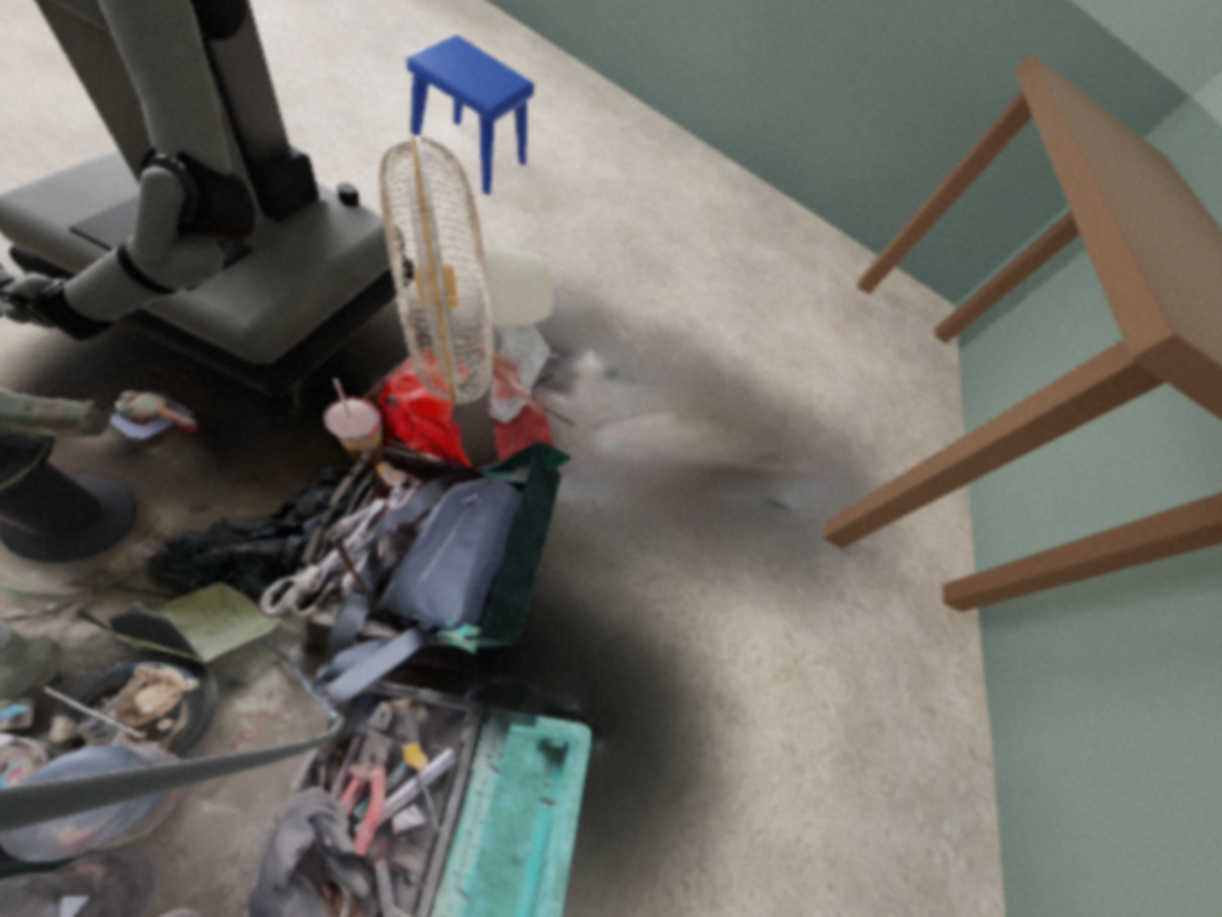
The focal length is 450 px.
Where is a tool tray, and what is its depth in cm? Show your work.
Location: (516, 891)
Edges: (442, 874), (564, 894)
Apparent span = sqrt((564 - 442)^2 + (894 - 874)^2) = 124 px
Real span ≈ 17.9 cm
Distance from the camera = focal length * real span / apparent span = 450 * 17.9 / 124 = 65.0 cm
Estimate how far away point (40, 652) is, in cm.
61.4
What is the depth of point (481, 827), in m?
0.68
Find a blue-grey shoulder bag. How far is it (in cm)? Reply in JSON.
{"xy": [432, 594], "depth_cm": 68.3}
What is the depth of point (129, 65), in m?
0.48
